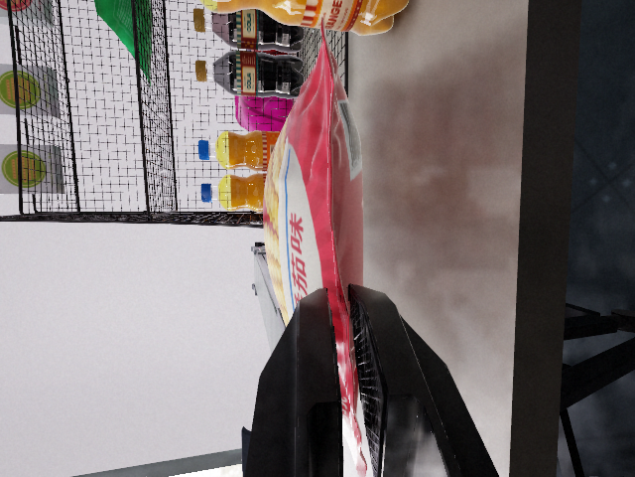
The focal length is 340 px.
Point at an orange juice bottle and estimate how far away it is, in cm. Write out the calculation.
Pixel: (238, 188)
Edges: (239, 176), (239, 209)
Apparent span = 209 - 176 = 33 px
Physical span: about 5.1 cm
Depth = focal length * physical span / apparent span = 340 * 5.1 / 33 = 52.5 cm
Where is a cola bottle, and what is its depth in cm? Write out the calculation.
Pixel: (245, 66)
Edges: (206, 71), (303, 77)
Apparent span = sqrt((303 - 206)^2 + (77 - 71)^2) = 97 px
Physical span: about 14.0 cm
Depth = focal length * physical span / apparent span = 340 * 14.0 / 97 = 49.1 cm
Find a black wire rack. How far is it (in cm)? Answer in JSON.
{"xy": [77, 214], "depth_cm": 52.9}
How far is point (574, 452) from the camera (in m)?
0.844
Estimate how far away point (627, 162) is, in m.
0.791
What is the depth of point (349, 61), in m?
0.324
